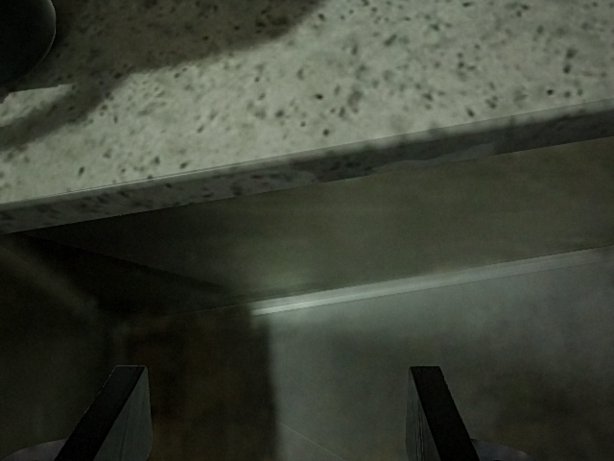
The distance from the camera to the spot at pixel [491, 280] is 34.9 cm.
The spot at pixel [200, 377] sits 35.1 cm from the camera.
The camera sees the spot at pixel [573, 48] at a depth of 22.3 cm.
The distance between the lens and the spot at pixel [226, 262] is 31.2 cm.
